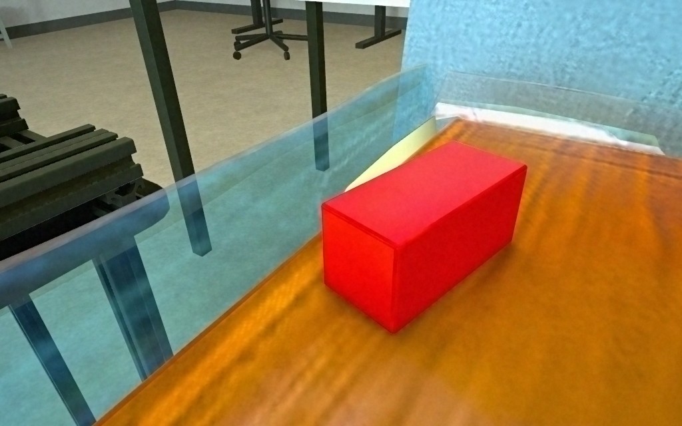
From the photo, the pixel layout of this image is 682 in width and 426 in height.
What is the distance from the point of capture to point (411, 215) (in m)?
0.116

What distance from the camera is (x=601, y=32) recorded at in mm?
336

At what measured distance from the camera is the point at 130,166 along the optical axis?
8.75 inches

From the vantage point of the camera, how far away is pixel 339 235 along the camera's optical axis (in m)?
0.121

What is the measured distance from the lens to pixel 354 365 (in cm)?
11.3

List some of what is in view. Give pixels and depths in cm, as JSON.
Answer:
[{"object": "long red block", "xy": [443, 213], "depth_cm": 11.6}]

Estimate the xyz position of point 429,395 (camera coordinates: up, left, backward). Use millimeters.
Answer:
(-43, -21, -105)

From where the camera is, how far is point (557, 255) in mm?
147

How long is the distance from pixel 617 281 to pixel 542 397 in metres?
0.054

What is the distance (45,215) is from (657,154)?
274 millimetres

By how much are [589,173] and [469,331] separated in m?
0.115

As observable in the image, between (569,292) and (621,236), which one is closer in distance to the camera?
(569,292)

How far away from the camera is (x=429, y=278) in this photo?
4.77 inches

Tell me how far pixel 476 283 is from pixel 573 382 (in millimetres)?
38

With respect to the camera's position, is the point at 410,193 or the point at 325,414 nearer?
the point at 325,414

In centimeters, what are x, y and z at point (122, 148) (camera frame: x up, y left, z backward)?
(3.1, 10.2, -21.1)

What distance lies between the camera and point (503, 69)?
15.08 inches
